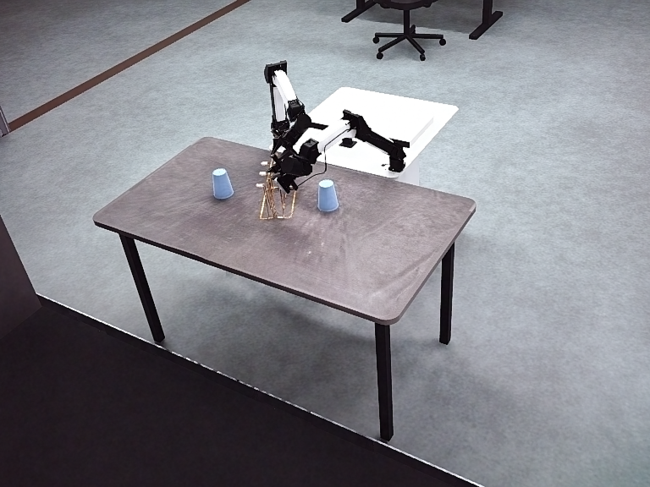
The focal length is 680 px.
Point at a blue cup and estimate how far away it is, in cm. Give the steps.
Pixel: (325, 195)
Edges: (328, 180), (328, 211)
Span in pixels = 211 - 180 = 31 px
True span ≈ 12.3 cm
Distance from the camera = focal length * true span / span in pixels = 680 * 12.3 / 31 = 269.8 cm
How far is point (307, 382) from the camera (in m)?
3.000
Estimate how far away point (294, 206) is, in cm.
276.5
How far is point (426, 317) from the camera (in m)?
3.262
